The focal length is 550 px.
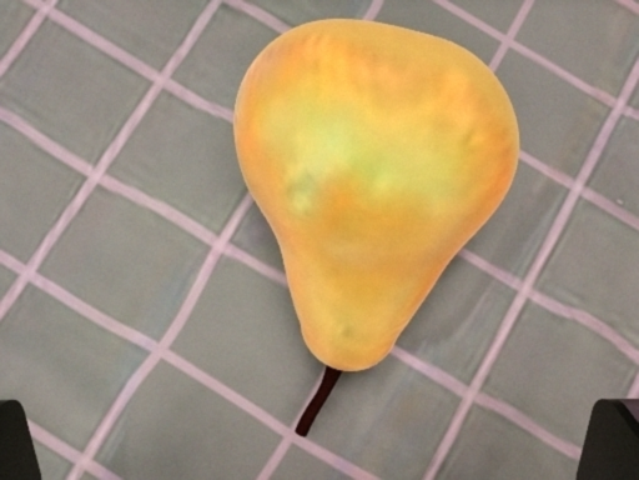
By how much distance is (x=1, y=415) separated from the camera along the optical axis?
3.01 inches

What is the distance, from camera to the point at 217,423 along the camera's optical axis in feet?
0.562

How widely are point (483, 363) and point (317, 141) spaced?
10.2cm

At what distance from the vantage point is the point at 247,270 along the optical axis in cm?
17.9

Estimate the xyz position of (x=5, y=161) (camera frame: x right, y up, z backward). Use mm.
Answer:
(-103, 26, -180)

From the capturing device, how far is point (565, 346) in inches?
7.17

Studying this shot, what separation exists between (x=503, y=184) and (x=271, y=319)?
84 millimetres

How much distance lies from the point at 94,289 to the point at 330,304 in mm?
81

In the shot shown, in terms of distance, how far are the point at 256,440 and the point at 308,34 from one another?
4.72 inches

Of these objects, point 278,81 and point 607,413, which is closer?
point 607,413

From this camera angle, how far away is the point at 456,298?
0.182 meters

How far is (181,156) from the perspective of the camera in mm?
184

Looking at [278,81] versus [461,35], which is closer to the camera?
[278,81]

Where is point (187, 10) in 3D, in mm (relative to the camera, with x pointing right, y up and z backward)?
(-46, 80, -192)

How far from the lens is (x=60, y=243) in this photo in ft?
0.580

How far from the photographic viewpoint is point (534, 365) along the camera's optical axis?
0.592ft

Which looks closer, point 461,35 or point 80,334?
point 80,334

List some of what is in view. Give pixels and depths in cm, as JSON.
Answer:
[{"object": "yellow pear", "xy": [398, 173], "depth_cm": 11.6}]
